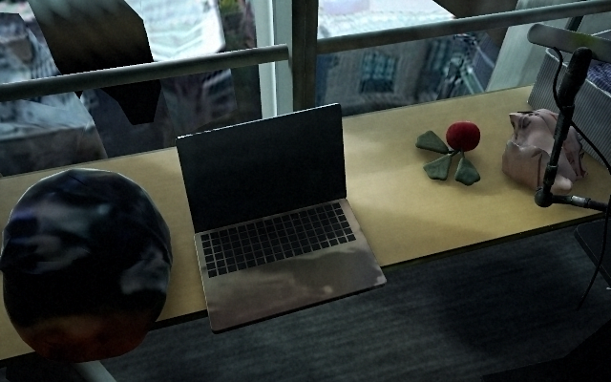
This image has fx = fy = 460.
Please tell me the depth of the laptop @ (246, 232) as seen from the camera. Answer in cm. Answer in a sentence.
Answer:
It's 95.0 centimetres away.
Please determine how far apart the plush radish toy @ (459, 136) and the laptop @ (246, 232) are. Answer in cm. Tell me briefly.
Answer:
Best guess: 53.8 centimetres.
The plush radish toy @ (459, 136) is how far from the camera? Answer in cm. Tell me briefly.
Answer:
Depth: 107.6 centimetres.
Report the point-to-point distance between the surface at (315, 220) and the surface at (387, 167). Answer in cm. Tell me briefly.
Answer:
Somewhere around 24.3 centimetres.
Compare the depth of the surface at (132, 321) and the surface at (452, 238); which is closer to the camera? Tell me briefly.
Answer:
The surface at (132, 321), it seems.
